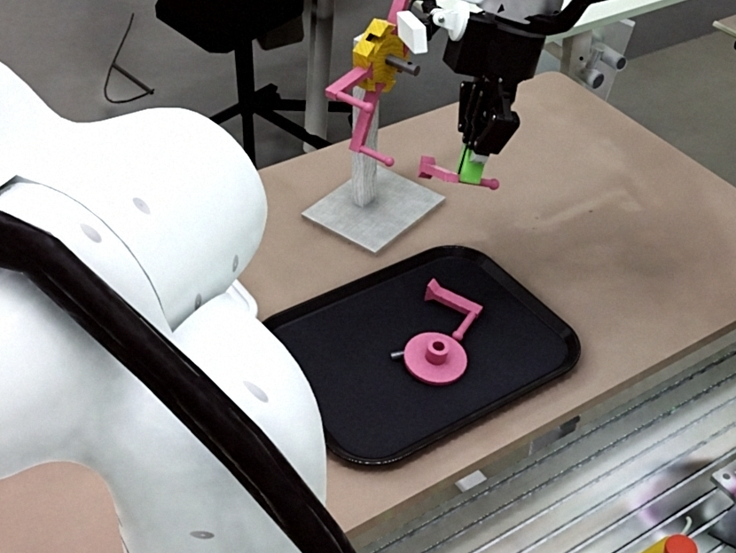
Relative to the camera, the stand at x=363, y=200 sits at a depth of 1.5 meters.
Relative to the camera, the pink disc at x=419, y=357 sits at a depth of 1.2 meters.
Relative to the camera, the pink angular bar at x=427, y=168 sits at a depth of 1.2 meters.
